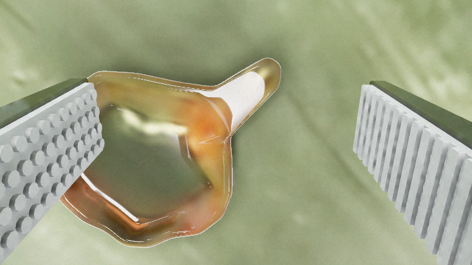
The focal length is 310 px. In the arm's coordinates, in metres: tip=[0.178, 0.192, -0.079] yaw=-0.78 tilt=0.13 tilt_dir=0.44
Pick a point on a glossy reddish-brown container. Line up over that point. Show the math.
Glossy reddish-brown container: at (154, 185)
Going straight down, the gripper lands at: (230, 96)
Gap right in the image ≈ -0.034 m
Gap up in the image ≈ -0.041 m
Image right, in the arm's axes = (cos(yaw), sin(yaw)) = (cos(-0.78), sin(-0.78)) = (0.711, -0.703)
Image up, in the arm's axes = (-sin(yaw), cos(yaw)) = (0.703, 0.711)
Move = gap right × image right + gap up × image up = -0.034 × (0.711, -0.703) + (-0.041) × (0.703, 0.711) = (-0.053, -0.005) m
Target = tip + move = (0.178, 0.192) + (-0.053, -0.005) = (0.125, 0.187) m
Distance to move = √((-0.053)² + (-0.005)²) = 0.053 m
Lined up to begin with (within 0.02 m)? 0.053 ≥ 0.02, so no
